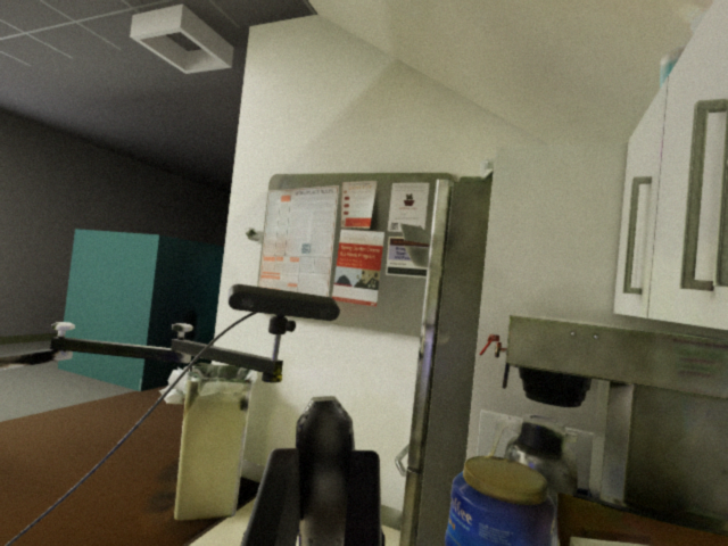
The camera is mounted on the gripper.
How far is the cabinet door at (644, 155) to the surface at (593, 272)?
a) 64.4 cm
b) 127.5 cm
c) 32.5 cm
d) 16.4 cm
c
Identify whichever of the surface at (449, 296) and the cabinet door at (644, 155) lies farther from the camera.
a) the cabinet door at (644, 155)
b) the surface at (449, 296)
b
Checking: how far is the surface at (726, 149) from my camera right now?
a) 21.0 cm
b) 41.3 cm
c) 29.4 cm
b
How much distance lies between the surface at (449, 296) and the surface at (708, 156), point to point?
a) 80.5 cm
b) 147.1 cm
a
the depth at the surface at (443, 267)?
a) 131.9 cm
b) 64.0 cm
a
